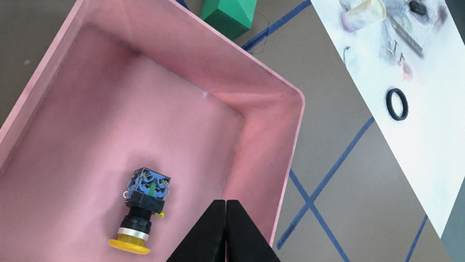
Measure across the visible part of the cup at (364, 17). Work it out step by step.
Physical size ≈ 4.9 cm
Opposite edges: (359, 4), (367, 25)
Apparent size = √((367 − 359)² + (25 − 4)²) = 22 px
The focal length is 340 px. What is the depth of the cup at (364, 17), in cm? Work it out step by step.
Depth = focal length × physical size / apparent size = 340 × 4.9 / 22 = 75.7 cm
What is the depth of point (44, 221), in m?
0.31
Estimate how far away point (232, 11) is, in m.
0.41
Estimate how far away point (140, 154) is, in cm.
36.6
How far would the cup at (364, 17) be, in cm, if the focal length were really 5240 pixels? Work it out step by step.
Depth = focal length × physical size / apparent size = 5240 × 4.9 / 22 = 1167.1 cm
